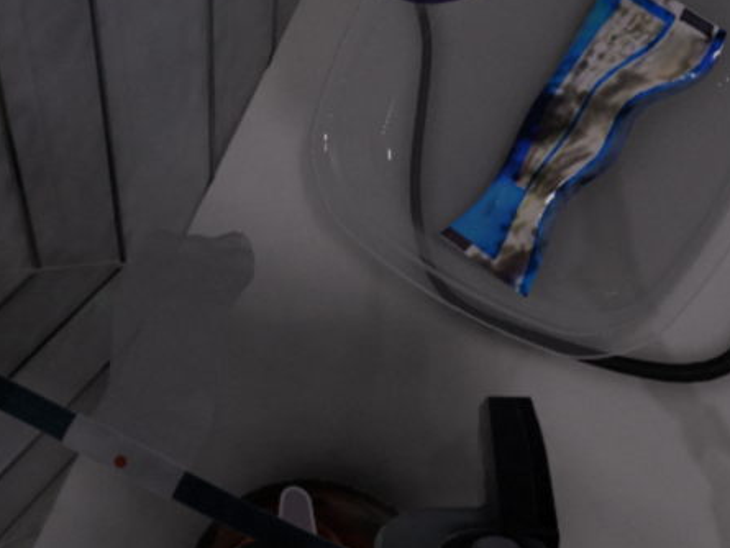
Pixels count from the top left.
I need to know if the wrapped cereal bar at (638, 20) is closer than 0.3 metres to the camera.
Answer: no
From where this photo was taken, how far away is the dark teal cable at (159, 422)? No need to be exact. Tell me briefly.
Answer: Measured from the camera, the dark teal cable at (159, 422) is 0.37 metres away.
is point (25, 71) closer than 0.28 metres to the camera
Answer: no
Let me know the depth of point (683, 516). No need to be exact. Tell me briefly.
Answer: Measured from the camera, point (683, 516) is 0.50 metres away.
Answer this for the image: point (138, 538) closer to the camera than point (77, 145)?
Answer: no
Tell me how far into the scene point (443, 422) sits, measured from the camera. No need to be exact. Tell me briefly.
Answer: The camera is separated from point (443, 422) by 0.53 metres.
